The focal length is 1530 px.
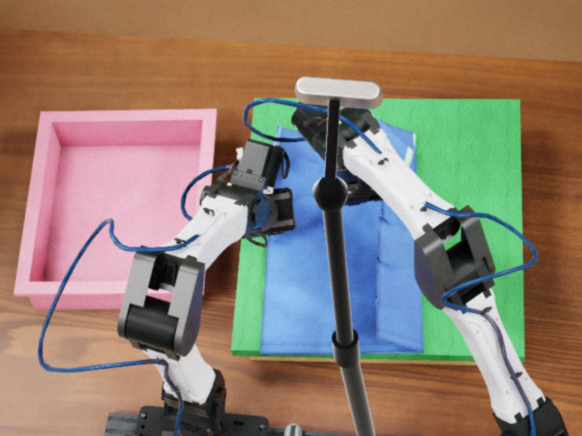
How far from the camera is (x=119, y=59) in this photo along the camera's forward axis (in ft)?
9.004

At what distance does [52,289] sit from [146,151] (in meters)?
0.338

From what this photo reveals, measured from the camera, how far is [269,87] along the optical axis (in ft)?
8.813

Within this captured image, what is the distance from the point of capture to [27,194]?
260.7 centimetres

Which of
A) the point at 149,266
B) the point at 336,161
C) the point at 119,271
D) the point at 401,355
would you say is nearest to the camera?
the point at 336,161

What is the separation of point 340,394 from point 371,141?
18.47 inches

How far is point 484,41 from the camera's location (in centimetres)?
265.0

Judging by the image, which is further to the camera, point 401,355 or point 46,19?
point 46,19

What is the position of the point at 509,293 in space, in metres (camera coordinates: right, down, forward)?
(0.334, 0.116, 2.354)

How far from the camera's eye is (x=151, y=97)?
2.695 meters

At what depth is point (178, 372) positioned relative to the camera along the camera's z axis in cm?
208.1

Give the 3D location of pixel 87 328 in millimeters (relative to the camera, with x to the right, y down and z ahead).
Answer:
(-326, 178, 2463)

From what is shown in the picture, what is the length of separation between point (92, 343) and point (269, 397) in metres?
0.304

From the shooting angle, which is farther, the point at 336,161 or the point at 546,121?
the point at 546,121

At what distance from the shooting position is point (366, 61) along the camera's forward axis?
8.859 feet

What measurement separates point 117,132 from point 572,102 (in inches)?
30.58

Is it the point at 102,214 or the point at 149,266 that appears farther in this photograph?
the point at 102,214

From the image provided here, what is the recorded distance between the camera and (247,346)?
2.341 meters

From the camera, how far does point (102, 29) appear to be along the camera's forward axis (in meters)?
2.765

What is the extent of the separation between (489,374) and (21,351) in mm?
779

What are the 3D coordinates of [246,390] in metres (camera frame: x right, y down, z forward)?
(-0.069, 0.268, 2.384)

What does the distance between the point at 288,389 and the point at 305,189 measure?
0.324m

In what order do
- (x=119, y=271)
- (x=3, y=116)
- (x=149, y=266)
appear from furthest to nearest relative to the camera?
(x=3, y=116), (x=119, y=271), (x=149, y=266)
